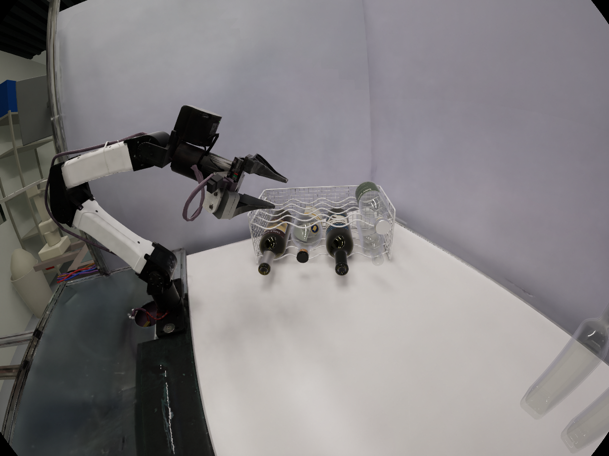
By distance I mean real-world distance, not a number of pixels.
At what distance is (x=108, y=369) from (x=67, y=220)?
32.2 centimetres

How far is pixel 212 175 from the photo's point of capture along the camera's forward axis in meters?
0.315

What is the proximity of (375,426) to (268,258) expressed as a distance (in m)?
0.439

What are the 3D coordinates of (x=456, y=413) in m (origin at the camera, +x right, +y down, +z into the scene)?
(0.238, 0.290, 0.268)

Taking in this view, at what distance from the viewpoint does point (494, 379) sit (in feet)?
0.979

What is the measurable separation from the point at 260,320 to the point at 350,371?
0.724ft

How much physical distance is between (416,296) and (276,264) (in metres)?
0.376

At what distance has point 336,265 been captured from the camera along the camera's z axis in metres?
0.568

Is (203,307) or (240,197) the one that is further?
(203,307)

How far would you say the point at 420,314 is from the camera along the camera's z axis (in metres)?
0.476

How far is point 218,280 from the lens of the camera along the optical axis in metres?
0.636

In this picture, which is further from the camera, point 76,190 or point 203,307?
point 203,307

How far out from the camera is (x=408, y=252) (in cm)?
69.0

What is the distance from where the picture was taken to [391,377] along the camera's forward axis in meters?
0.357

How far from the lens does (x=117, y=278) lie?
2.139ft

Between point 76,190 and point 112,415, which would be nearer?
point 112,415

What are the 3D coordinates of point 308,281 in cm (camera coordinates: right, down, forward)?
(1.0, 13.2, 61.5)
